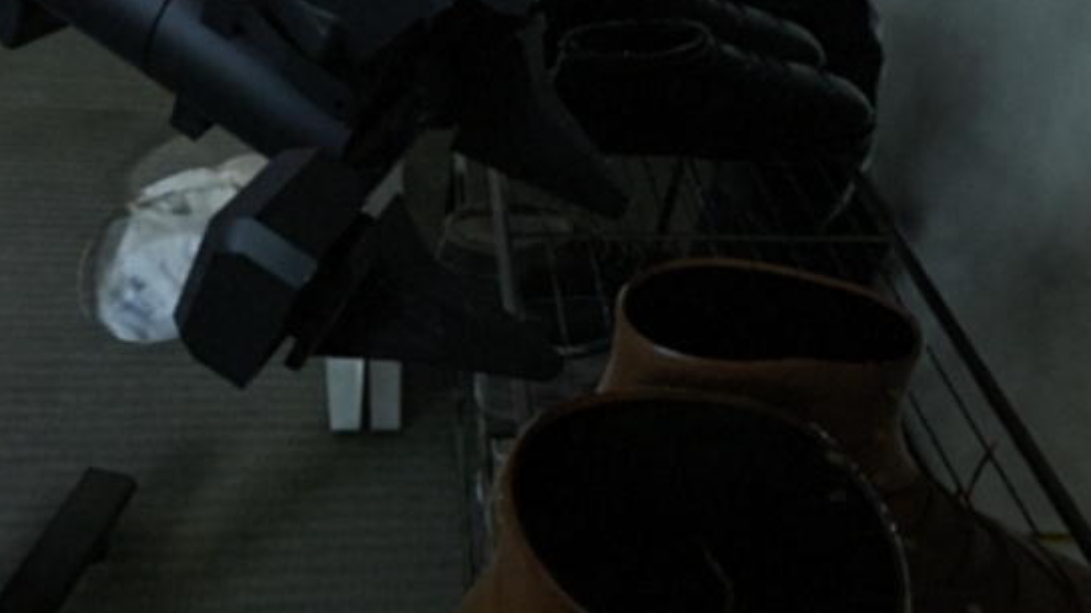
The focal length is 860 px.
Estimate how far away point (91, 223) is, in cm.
132.4
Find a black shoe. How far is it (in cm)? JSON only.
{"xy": [696, 83], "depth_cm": 61.1}
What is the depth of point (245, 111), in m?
0.261
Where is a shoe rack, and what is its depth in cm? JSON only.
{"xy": [1001, 409], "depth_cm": 49.6}
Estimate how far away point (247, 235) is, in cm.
20.1
